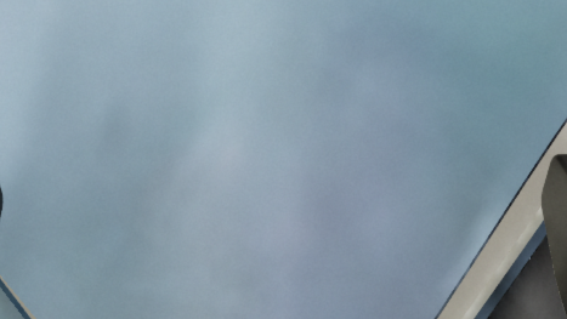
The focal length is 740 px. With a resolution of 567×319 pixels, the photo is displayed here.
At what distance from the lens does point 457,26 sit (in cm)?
11.8

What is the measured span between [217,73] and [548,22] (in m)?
0.06

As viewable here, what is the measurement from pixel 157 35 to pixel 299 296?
6.2 cm

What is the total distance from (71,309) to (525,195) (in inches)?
3.57

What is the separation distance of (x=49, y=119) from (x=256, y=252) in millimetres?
64

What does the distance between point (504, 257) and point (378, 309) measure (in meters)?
0.03

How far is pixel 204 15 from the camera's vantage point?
14.6 cm

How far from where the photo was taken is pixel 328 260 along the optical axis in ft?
0.41

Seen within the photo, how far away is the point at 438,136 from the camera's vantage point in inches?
4.55

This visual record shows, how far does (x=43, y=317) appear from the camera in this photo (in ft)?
0.50

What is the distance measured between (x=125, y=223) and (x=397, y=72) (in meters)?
0.07

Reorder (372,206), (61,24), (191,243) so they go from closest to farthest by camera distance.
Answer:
(372,206) → (191,243) → (61,24)

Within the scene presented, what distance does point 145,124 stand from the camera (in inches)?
5.94

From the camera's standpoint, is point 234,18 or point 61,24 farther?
point 61,24

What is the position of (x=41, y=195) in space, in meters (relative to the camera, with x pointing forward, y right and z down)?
(0.163, -0.053, 0.008)

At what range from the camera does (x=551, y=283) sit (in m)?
0.13

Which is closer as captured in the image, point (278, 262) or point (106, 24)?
point (278, 262)

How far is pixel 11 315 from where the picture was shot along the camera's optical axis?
6.27 inches

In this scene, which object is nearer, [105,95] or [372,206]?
[372,206]

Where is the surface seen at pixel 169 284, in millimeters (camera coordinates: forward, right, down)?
(141, -22, 24)

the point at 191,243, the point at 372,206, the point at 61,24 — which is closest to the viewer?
the point at 372,206

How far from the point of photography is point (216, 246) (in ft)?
0.45

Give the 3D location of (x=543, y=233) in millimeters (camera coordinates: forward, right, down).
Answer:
(131, 46, 13)
